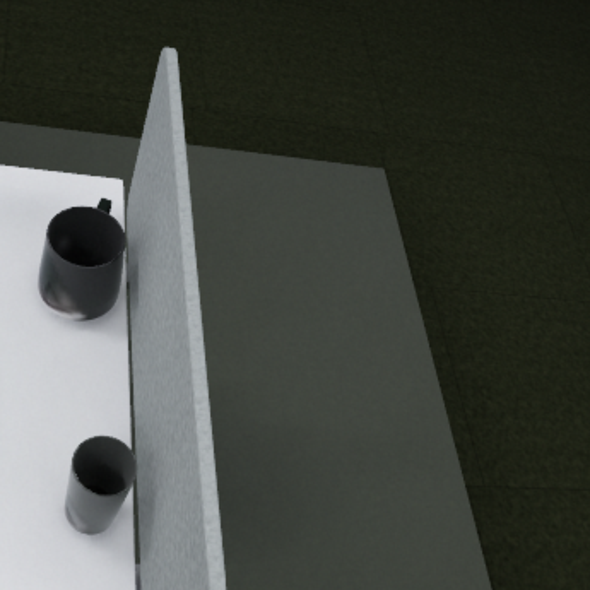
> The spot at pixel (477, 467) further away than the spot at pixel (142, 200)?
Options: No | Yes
Yes
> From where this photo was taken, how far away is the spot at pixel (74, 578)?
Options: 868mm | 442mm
868mm
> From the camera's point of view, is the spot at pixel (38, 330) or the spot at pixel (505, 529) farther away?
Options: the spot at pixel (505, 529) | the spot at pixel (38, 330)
the spot at pixel (505, 529)
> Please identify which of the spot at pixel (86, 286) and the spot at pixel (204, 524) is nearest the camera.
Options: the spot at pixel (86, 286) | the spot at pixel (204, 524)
the spot at pixel (204, 524)
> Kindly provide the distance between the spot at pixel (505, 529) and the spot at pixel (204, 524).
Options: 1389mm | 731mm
1389mm
